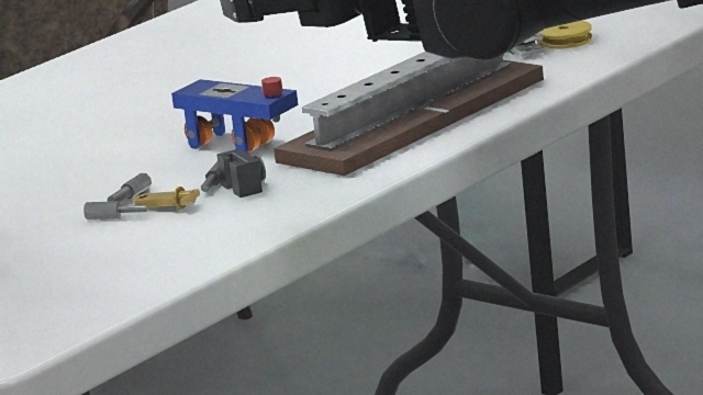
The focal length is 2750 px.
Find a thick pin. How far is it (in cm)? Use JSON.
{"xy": [140, 179], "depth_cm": 247.1}
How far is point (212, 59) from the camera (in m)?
2.85
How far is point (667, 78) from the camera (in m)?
2.74
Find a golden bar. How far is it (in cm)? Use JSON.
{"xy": [155, 199], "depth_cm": 242.2}
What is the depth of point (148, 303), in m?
2.22
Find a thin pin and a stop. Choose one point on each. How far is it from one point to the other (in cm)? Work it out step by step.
Thin pin: at (96, 214), depth ≈ 241.5 cm
Stop: at (245, 173), depth ≈ 242.9 cm
Gap in the image plane ≈ 13.5 cm
Depth gap = 242.9 - 241.5 = 1.4 cm
Distance = √(gap in the image plane² + depth gap²) = √(13.5² + 1.4²) = 13.6 cm
